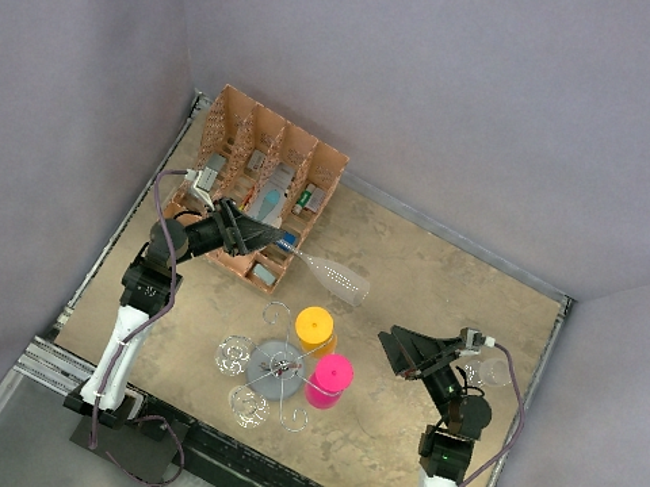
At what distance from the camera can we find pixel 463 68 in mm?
1078

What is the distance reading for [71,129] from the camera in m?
1.193

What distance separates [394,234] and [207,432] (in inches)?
27.14

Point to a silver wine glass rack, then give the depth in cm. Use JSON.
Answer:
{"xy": [282, 363], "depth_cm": 127.6}

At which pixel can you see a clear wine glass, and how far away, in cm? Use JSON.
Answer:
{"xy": [345, 291], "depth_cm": 116.5}

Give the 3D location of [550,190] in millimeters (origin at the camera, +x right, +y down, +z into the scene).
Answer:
(457, -108, 1293)

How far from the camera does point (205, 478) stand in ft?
4.966

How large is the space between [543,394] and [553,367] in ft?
0.258

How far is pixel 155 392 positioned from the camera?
5.072 feet

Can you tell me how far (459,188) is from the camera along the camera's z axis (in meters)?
1.492

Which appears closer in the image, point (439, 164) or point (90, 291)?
point (439, 164)

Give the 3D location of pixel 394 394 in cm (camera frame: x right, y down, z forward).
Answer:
(17.7, 38.2, 162.1)

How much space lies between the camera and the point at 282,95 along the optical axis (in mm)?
1516

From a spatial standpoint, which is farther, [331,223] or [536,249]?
[331,223]

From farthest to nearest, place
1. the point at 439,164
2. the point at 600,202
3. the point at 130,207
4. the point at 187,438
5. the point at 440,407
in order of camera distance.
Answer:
the point at 130,207 → the point at 187,438 → the point at 439,164 → the point at 600,202 → the point at 440,407

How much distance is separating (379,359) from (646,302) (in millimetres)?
638

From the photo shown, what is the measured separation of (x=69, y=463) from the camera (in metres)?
1.482

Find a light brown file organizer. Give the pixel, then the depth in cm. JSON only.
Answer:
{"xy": [302, 144], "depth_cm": 151.9}

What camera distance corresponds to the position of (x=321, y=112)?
1.496m

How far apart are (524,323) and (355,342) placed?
18.24 inches
